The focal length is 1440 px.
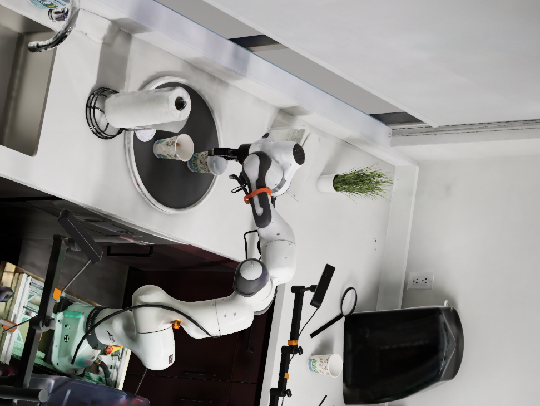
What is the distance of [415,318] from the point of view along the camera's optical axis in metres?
5.356

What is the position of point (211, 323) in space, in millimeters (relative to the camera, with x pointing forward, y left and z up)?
(4254, 172, -356)

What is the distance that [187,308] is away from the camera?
426.6 centimetres

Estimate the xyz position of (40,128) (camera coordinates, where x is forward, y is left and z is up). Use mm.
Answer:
(4381, 698, 225)

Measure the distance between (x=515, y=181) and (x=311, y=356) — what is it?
102.5 centimetres

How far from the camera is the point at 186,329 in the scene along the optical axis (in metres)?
4.271

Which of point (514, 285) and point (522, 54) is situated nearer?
point (522, 54)

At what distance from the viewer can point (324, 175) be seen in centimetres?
547.9

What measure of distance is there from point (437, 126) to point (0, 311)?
6.400 feet

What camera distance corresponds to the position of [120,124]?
14.765ft

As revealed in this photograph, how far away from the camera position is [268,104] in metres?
5.225

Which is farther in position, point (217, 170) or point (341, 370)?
point (341, 370)

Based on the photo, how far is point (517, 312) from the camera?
5.350 m

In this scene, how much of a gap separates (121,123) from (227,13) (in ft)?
1.608

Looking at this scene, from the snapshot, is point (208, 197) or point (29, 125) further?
point (208, 197)

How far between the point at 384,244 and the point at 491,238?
1.566ft

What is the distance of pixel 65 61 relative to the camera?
4.458 meters
